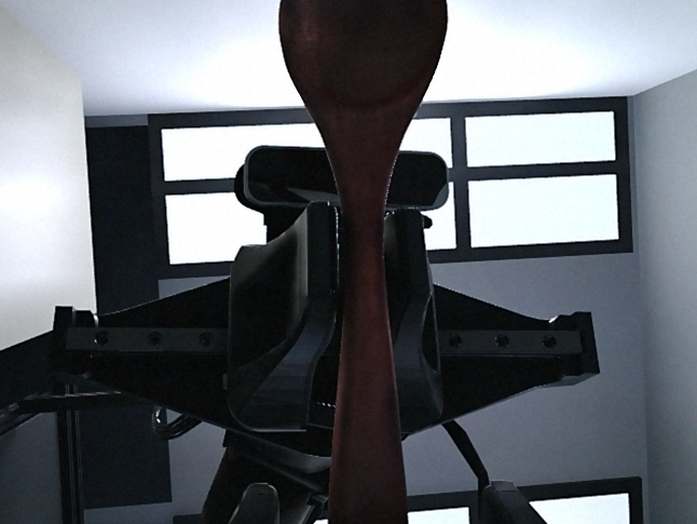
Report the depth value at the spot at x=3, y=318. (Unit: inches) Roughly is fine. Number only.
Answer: 54
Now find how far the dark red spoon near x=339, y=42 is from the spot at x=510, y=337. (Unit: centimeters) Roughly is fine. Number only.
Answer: 10
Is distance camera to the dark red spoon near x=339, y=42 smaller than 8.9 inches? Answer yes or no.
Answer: yes
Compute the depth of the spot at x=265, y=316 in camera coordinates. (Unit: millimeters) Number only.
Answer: 203
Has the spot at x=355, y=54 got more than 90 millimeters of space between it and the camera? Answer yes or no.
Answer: yes
